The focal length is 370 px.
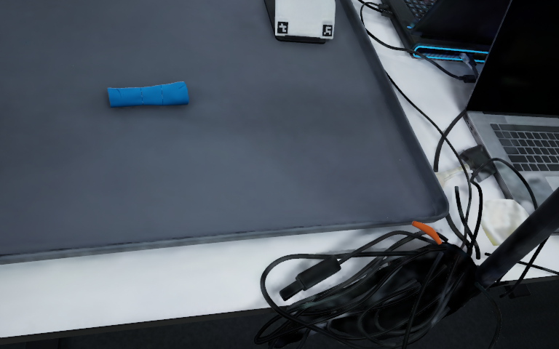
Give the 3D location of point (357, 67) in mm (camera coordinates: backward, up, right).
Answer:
(-708, 203, 147)

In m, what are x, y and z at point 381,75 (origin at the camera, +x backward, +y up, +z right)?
(-0.688, 0.183, 0.187)

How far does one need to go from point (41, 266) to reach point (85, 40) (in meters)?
0.360

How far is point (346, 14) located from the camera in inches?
31.34

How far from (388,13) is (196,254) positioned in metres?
0.668

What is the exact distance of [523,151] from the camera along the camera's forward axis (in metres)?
0.675

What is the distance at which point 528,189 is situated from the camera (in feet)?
1.846

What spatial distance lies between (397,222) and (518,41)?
1.360 feet

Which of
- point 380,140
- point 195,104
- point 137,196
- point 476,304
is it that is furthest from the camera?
point 476,304

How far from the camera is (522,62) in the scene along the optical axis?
2.210ft

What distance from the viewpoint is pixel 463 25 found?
754 millimetres

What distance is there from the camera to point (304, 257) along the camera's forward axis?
1.517 feet

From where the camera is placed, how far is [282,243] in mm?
478

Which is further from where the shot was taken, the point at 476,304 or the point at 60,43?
the point at 476,304

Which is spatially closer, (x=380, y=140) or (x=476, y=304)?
(x=380, y=140)

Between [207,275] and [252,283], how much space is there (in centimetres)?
5.3

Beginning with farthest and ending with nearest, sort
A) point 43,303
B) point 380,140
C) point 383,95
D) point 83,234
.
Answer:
point 383,95, point 380,140, point 83,234, point 43,303

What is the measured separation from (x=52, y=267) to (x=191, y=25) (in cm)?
45.5

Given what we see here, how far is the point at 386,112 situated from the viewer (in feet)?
2.161

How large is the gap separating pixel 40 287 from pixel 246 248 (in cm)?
22.1

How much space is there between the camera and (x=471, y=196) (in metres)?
0.583

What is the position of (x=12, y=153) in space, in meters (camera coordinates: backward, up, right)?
(-0.452, 0.025, -0.323)

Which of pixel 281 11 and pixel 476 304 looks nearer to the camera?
pixel 281 11
